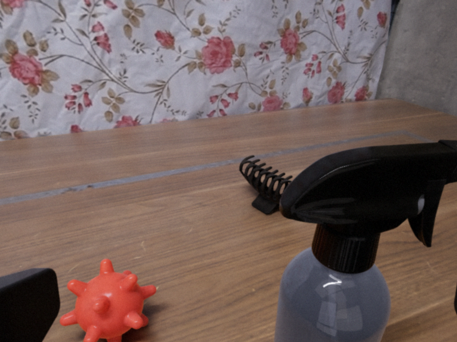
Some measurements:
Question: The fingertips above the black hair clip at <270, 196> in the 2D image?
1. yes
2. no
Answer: 2. no

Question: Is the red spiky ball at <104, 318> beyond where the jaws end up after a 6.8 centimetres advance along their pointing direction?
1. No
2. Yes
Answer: 2. Yes

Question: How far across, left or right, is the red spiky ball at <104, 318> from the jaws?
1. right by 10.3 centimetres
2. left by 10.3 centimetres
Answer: 2. left by 10.3 centimetres

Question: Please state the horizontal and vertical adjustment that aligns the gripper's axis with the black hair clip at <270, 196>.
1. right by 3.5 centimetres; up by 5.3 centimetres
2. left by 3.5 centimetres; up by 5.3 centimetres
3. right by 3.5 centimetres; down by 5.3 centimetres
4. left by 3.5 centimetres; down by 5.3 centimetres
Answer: 3. right by 3.5 centimetres; down by 5.3 centimetres

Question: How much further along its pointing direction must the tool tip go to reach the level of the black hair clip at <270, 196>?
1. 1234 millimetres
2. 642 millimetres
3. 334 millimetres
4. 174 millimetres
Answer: 3. 334 millimetres

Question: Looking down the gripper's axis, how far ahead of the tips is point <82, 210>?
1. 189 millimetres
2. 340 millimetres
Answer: 2. 340 millimetres

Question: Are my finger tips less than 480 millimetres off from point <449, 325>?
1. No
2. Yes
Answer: 2. Yes

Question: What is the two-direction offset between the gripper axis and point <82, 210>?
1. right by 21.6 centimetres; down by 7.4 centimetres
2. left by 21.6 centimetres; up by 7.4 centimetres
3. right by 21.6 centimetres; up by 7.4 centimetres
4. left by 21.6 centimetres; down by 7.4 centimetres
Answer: 4. left by 21.6 centimetres; down by 7.4 centimetres

